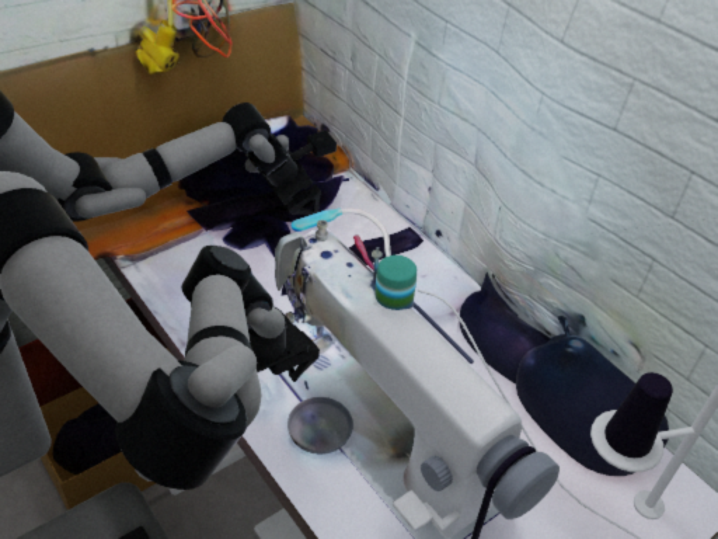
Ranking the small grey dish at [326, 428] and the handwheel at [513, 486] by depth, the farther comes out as the small grey dish.
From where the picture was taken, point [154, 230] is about 1483mm away.
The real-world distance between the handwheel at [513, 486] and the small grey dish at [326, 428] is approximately 354mm.
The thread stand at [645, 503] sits 1129mm from the camera.
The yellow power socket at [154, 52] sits 1416mm from the camera.
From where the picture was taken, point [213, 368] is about 617mm away.
